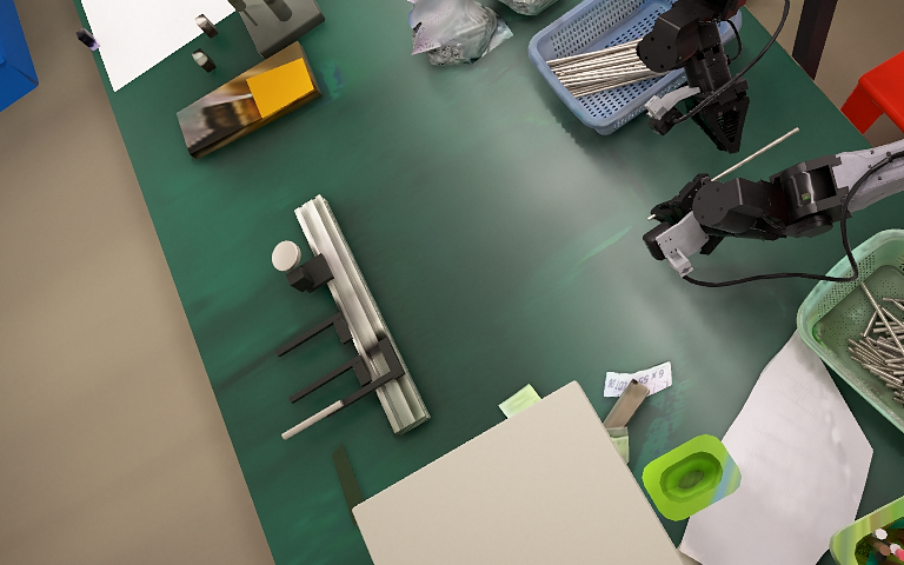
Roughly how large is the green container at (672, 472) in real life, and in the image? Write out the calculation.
Physical span ≈ 10.0 cm
Edge pixels: (652, 499), (730, 455)
Span in pixels = √((730 − 652)² + (499 − 455)²) = 90 px
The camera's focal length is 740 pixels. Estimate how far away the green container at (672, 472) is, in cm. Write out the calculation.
Distance = focal length × physical span / span in pixels = 740 × 10.0 / 90 = 82.2 cm
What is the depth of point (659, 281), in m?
1.216
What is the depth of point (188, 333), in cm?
235.5
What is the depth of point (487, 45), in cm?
144.8
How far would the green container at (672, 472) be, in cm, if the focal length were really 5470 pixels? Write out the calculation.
Distance = focal length × physical span / span in pixels = 5470 × 10.0 / 90 = 607.8 cm
